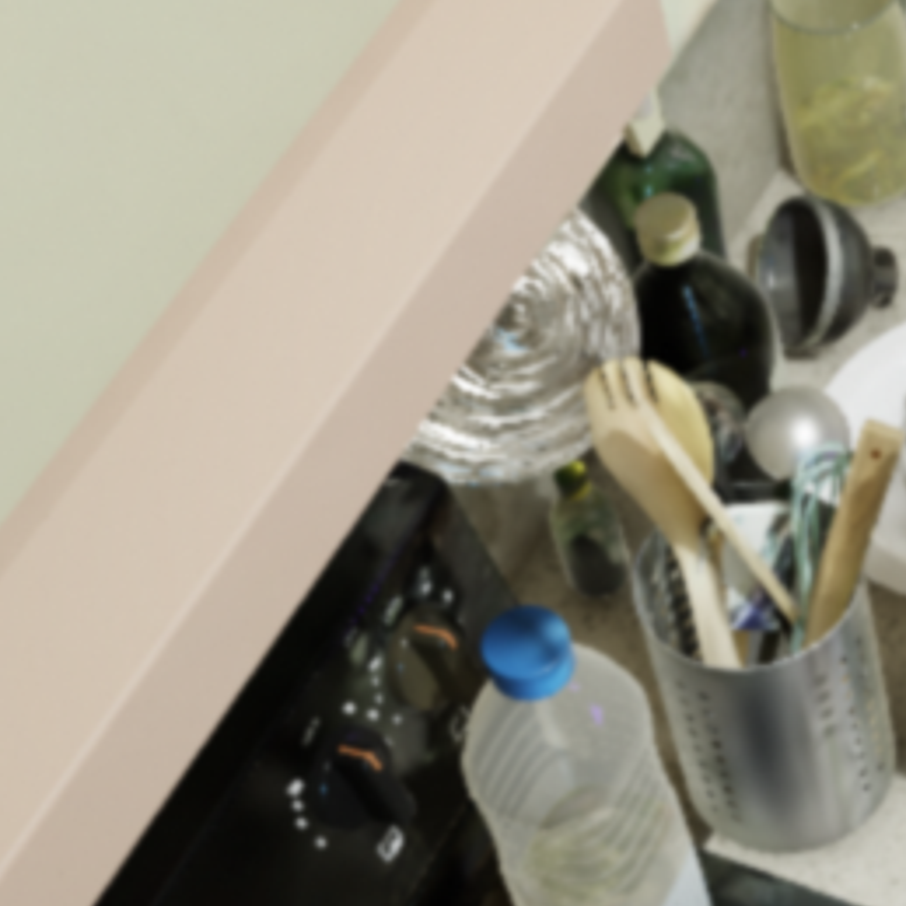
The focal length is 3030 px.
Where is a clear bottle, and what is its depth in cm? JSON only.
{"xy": [575, 739], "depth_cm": 137.8}
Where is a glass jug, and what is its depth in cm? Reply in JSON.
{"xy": [841, 15], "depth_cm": 192.5}
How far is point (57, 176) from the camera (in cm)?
85.5
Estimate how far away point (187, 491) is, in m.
0.891
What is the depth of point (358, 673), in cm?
139.7
